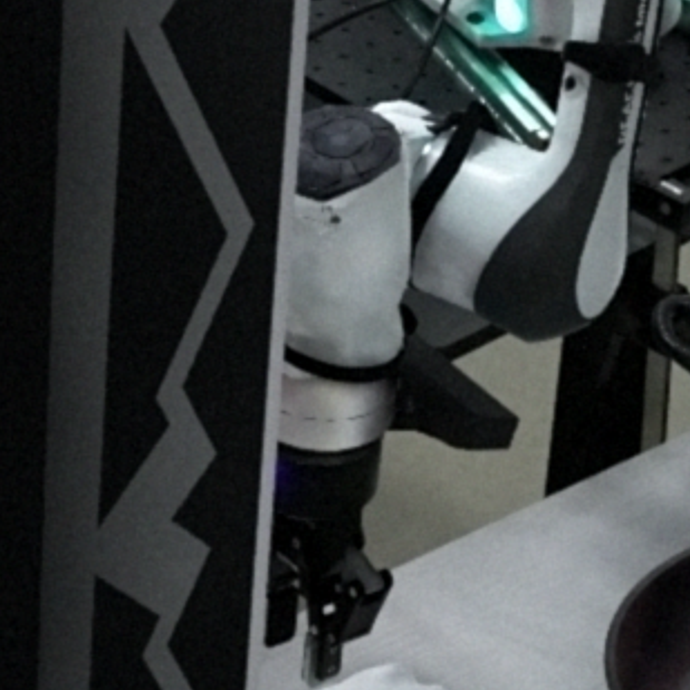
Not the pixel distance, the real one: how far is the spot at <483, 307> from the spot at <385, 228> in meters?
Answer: 0.09 metres
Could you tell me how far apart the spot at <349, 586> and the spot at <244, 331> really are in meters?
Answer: 1.24 metres
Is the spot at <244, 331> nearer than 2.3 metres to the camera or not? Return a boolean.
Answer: True
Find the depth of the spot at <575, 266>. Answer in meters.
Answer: 2.59 metres
